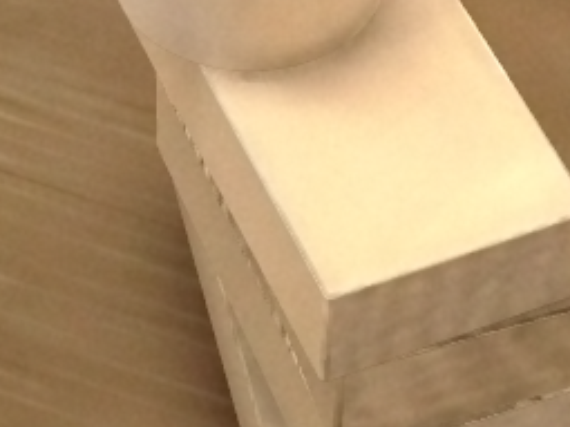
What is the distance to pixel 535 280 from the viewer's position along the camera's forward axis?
277 millimetres

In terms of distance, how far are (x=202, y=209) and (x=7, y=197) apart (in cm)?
3.8

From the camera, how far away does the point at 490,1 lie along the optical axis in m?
0.371

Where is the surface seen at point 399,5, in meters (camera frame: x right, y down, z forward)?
(0.012, -0.022, 0.288)

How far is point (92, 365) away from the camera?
0.331m

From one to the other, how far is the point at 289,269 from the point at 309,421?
29 millimetres

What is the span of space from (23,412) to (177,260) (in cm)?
2.9

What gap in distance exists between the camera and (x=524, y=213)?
0.888 feet

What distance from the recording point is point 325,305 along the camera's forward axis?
26.5 centimetres

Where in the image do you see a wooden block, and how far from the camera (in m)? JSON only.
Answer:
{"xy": [347, 226], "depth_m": 0.269}

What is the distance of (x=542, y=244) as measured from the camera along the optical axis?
0.893 ft

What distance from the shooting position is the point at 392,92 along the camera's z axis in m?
0.280

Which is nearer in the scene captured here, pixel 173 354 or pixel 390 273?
pixel 390 273

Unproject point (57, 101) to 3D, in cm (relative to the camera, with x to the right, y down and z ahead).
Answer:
(-3.0, -1.5, 35.7)

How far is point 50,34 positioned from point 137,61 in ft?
0.042

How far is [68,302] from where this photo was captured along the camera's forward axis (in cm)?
33.6

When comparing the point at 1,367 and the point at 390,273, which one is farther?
the point at 1,367
